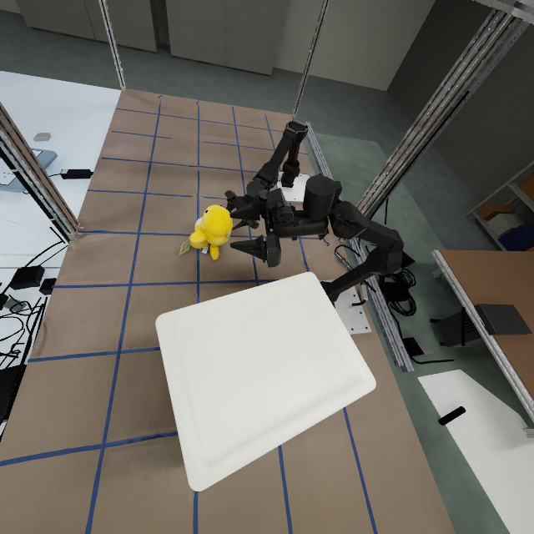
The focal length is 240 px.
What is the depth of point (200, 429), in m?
0.337
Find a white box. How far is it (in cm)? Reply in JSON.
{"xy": [295, 355], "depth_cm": 42.2}
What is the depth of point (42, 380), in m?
0.676
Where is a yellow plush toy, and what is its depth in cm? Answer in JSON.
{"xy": [208, 229], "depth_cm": 86.4}
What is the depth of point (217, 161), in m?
1.366
